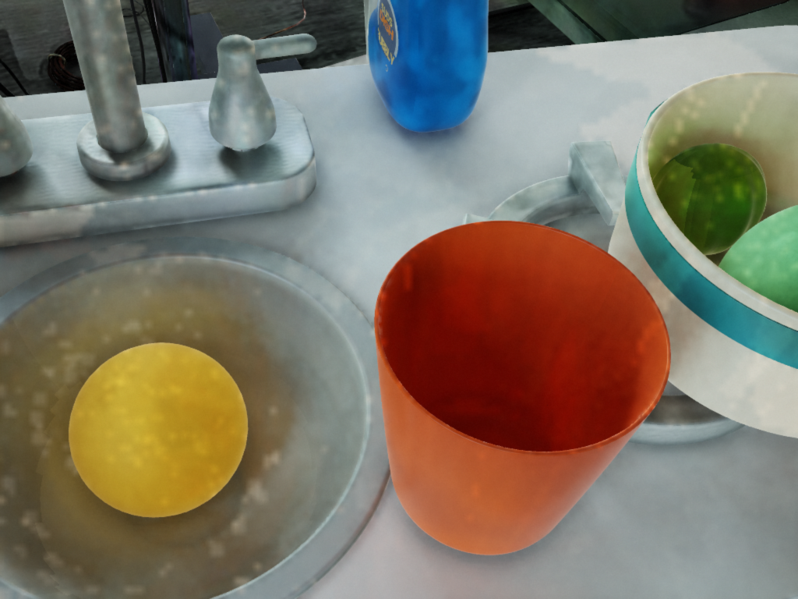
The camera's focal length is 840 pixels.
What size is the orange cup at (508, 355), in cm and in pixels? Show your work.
True size ≈ 9.3 cm
Edge pixels: (395, 491), (599, 247)
Size in pixels = √((599 - 395)² + (491 - 247)²) = 318 px
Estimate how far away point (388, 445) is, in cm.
24.8
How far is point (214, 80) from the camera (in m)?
0.417
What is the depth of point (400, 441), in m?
0.227
